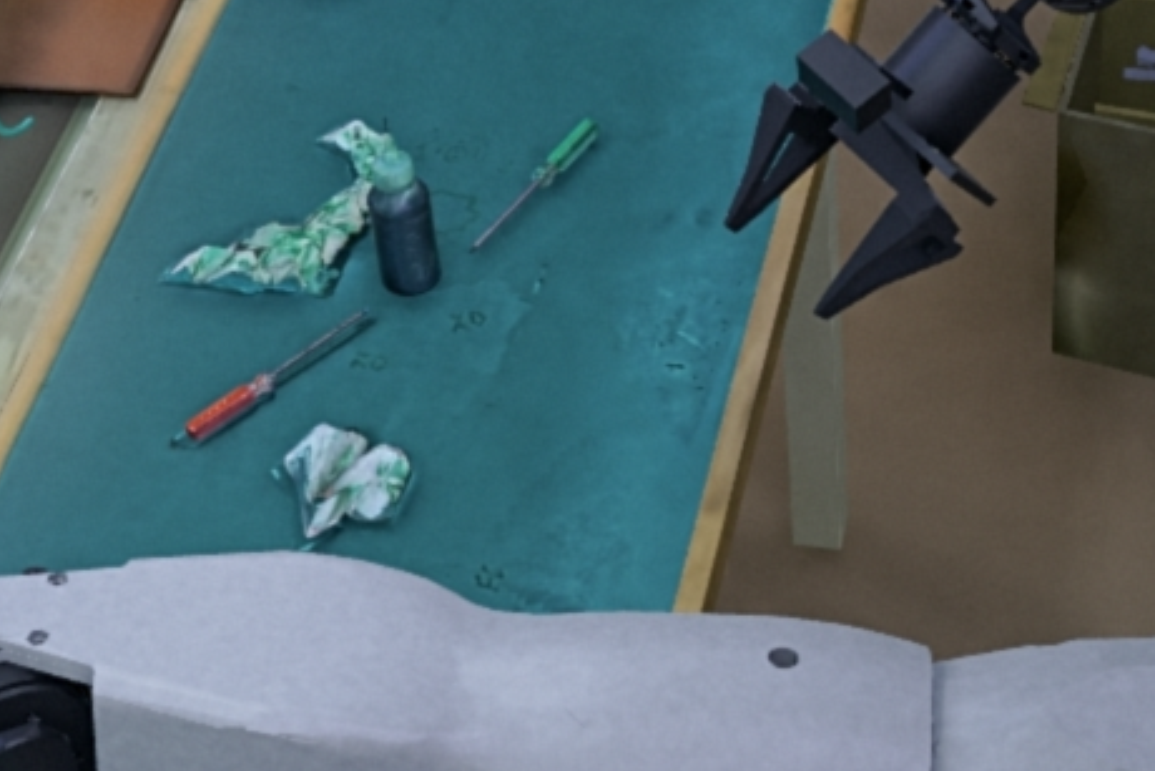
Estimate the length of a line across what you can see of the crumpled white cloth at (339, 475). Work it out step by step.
Actual size ≈ 6.0 cm
Edge pixels: (296, 484), (408, 462)
Apparent size = sqrt((408 - 296)^2 + (484 - 462)^2) = 114 px
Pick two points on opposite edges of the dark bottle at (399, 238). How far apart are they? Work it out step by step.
Actual size ≈ 3.4 cm
Edge pixels: (374, 243), (436, 232)
Apparent size = sqrt((436 - 374)^2 + (243 - 232)^2) = 63 px
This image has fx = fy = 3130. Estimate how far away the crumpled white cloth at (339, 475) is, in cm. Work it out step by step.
Distance from the camera = focal length * actual size / apparent size = 3130 * 6.0 / 114 = 164.7 cm
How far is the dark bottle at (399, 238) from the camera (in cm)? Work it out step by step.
Distance from the camera = focal length * actual size / apparent size = 3130 * 3.4 / 63 = 168.9 cm
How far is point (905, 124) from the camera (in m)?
1.533
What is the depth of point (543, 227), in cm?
177.0
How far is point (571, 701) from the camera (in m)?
1.022
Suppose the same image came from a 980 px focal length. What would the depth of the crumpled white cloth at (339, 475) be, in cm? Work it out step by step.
Distance from the camera = focal length * actual size / apparent size = 980 * 6.0 / 114 = 51.6 cm
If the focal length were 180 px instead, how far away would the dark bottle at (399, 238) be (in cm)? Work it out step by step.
Distance from the camera = focal length * actual size / apparent size = 180 * 3.4 / 63 = 9.7 cm
